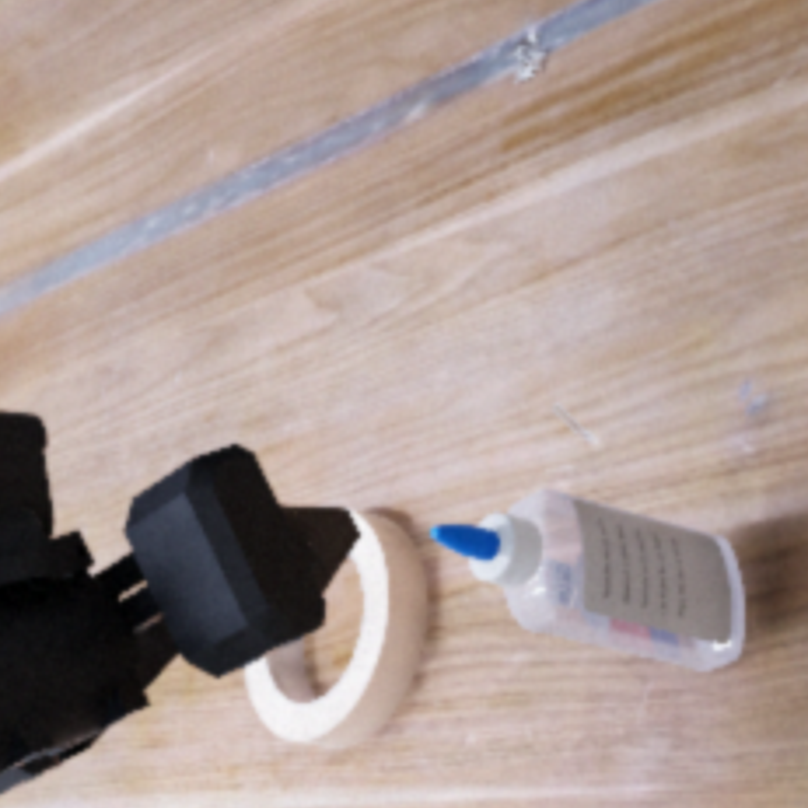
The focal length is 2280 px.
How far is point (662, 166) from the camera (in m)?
1.00
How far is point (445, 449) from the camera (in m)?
1.09
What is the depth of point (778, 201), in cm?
93.2
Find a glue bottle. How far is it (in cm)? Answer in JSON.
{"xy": [582, 561], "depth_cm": 86.2}
